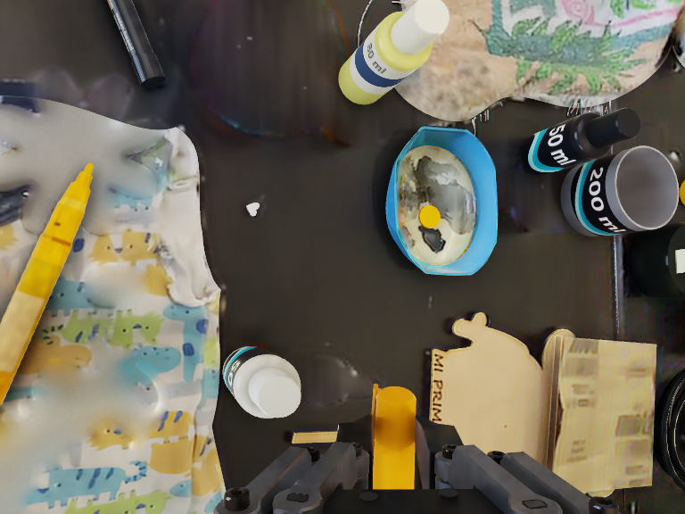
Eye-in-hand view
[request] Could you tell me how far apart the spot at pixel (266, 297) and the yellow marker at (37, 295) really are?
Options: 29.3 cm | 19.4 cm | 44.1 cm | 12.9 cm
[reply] 12.9 cm
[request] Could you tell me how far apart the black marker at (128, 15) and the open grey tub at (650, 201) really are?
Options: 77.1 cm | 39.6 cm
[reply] 39.6 cm
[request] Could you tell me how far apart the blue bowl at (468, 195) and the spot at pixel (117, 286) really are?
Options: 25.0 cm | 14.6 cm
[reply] 25.0 cm
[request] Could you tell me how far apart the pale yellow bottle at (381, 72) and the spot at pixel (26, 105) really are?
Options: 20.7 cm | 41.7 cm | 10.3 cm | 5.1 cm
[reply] 20.7 cm
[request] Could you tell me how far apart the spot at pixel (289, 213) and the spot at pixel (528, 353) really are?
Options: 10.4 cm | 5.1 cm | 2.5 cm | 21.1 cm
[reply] 21.1 cm
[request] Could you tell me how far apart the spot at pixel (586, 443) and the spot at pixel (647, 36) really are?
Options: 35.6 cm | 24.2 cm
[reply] 35.6 cm
